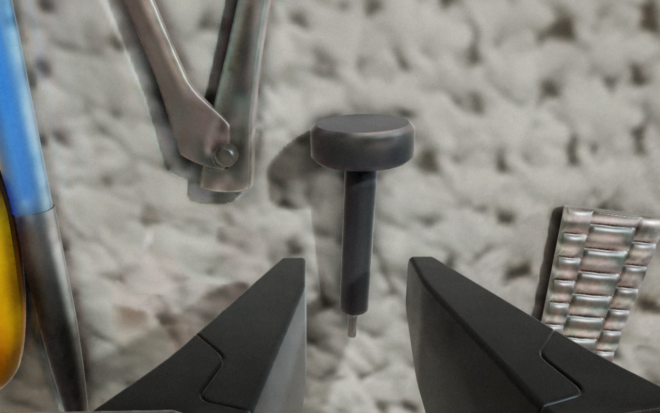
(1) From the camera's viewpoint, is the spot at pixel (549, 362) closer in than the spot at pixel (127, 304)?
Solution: yes
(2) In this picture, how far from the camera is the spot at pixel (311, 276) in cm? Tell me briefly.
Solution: I'd estimate 13.0 cm.
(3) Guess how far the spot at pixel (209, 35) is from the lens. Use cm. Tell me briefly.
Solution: Estimated at 11.4 cm.
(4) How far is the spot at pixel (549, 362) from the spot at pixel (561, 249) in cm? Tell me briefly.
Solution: Estimated: 6.1 cm.
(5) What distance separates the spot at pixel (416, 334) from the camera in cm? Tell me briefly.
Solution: Close to 10.2 cm.
